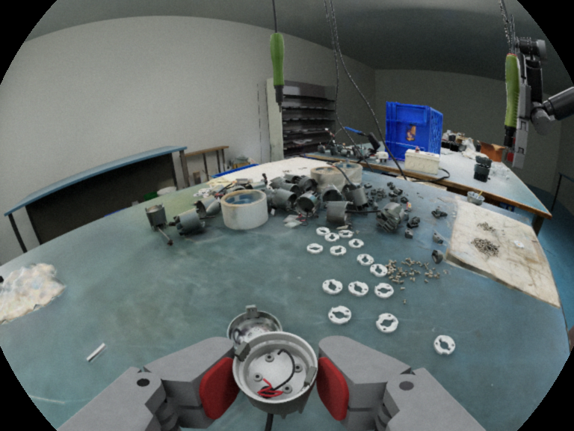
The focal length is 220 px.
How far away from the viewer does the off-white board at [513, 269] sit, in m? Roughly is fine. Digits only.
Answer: 0.22
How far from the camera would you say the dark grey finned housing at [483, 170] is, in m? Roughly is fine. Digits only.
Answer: 0.68
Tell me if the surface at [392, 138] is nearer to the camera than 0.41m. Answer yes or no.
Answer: No.
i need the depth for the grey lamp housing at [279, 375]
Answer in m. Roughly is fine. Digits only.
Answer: 0.10
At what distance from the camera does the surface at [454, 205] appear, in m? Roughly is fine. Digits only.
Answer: 0.45
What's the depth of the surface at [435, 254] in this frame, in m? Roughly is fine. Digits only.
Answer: 0.29
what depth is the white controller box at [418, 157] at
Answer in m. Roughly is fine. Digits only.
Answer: 0.79
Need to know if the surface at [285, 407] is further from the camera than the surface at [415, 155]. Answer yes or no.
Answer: No.
